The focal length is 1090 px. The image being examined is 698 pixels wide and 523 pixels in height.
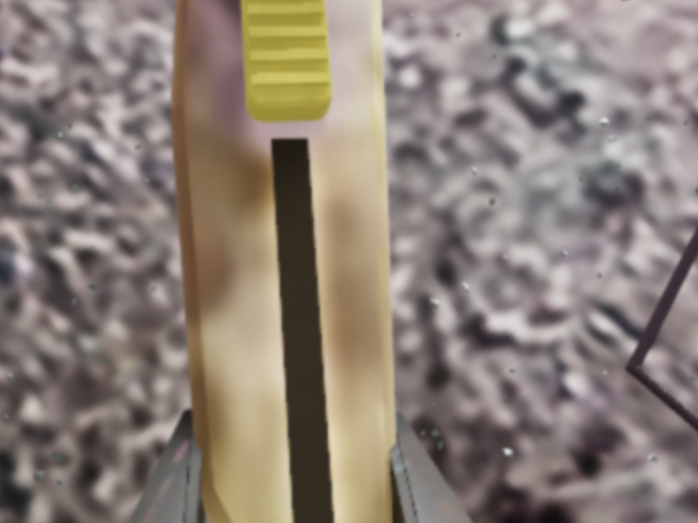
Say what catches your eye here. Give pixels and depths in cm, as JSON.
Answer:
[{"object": "yellow utility knife", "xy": [320, 306], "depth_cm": 12.3}]

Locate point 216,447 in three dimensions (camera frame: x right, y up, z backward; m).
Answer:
(-0.014, -0.020, -0.117)

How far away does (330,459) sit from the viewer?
0.389 ft

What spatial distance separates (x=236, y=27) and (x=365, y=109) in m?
0.019

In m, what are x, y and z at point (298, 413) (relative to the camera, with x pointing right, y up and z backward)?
(-0.006, -0.016, -0.119)

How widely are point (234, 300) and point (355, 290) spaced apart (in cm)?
1.4

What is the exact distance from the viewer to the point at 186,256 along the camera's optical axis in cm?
12.4

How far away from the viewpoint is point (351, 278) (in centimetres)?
12.4

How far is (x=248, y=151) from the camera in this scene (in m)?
0.127

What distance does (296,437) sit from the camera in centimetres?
11.8

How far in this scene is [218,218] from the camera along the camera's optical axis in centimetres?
12.4

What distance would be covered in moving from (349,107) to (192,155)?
20mm

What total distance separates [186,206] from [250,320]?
0.016 meters

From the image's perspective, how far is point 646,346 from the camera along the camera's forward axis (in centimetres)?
33.4

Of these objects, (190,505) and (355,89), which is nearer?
(190,505)

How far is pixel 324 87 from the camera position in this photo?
0.125 m
